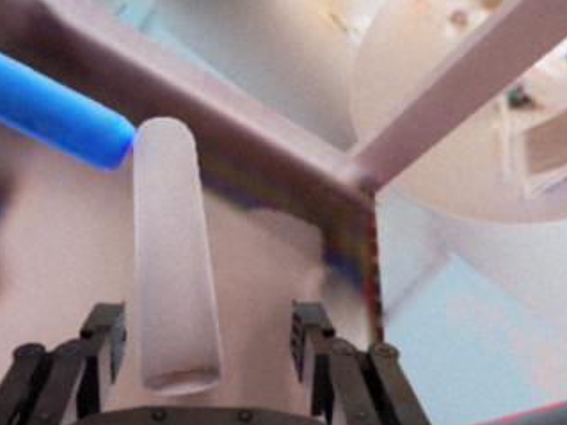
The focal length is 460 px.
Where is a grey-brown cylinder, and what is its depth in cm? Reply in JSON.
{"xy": [167, 264], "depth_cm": 19.3}
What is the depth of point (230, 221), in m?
0.269
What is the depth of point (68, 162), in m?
0.239
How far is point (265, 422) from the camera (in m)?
0.087
